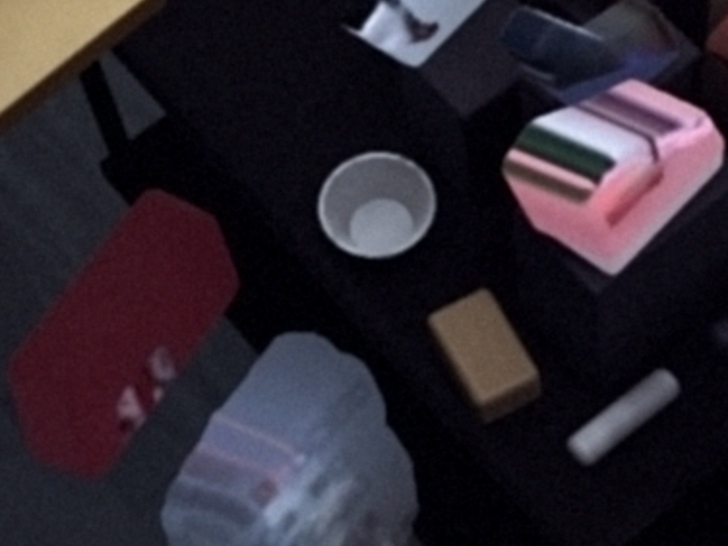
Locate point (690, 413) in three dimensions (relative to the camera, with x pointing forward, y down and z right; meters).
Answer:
(1.709, 0.098, 0.228)

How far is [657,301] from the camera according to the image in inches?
65.30

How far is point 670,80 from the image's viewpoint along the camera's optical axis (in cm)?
163.7

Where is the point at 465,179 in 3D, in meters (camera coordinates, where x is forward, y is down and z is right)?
(1.762, -0.067, 0.073)

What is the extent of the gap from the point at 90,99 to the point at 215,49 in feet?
1.132

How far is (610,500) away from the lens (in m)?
1.687

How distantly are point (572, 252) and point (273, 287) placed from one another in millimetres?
698

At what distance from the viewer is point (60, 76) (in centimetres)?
162.8

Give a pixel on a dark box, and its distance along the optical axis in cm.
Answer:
[576,312], 163.1 cm

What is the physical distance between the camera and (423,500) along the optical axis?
2147 millimetres

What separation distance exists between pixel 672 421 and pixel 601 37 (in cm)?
29.6

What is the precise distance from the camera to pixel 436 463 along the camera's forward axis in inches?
85.07

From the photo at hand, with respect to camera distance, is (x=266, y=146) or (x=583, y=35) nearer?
(x=583, y=35)

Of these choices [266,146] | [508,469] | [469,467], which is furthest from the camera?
[469,467]

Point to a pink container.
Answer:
(620,159)

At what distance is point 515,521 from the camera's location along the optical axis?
2130 mm

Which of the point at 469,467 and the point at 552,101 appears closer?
the point at 552,101

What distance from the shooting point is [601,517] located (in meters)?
1.682

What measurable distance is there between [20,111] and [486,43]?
0.326 m
